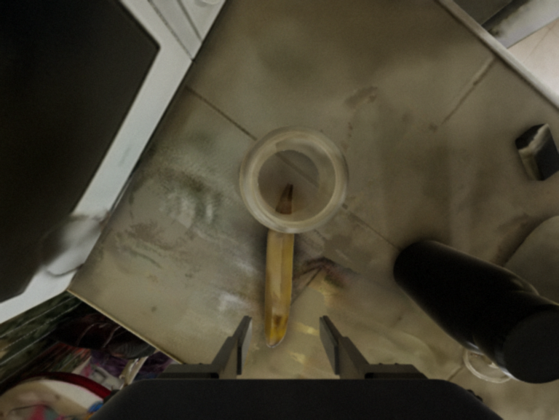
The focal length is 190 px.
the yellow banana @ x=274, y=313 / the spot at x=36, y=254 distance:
25 centimeters.
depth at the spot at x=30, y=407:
82 centimeters.
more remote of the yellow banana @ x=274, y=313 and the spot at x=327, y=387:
The yellow banana @ x=274, y=313.
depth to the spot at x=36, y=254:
19 centimeters.
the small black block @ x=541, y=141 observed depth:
23 centimeters.
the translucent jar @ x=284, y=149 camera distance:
24 centimeters.
